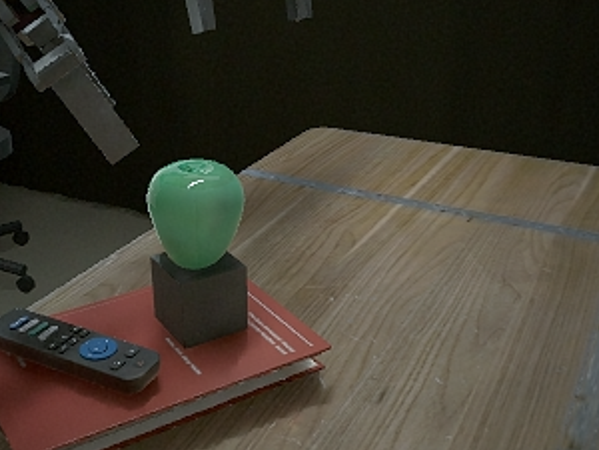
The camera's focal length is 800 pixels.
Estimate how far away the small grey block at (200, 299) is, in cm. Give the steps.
Actual size ≈ 7.3 cm
Opposite edges: (153, 301), (247, 298)
Apparent size = √((247 − 153)² + (301 − 298)²) = 94 px
Distance = focal length × actual size ÷ apparent size = 800 × 7.3 ÷ 94 = 62.1 cm
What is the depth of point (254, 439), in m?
0.56
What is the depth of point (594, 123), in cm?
214.6
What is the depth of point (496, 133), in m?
2.28
